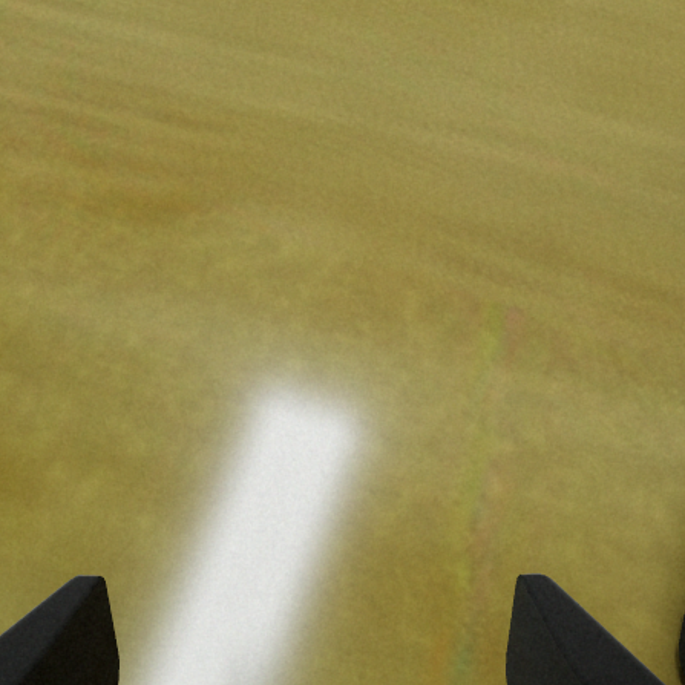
| spatial distance point 466,662 to point 13,607 (inches) | 3 |
| range to point 2,288 (inches) | 6 |
| farther of point 45,118 and point 409,586 | point 45,118 |
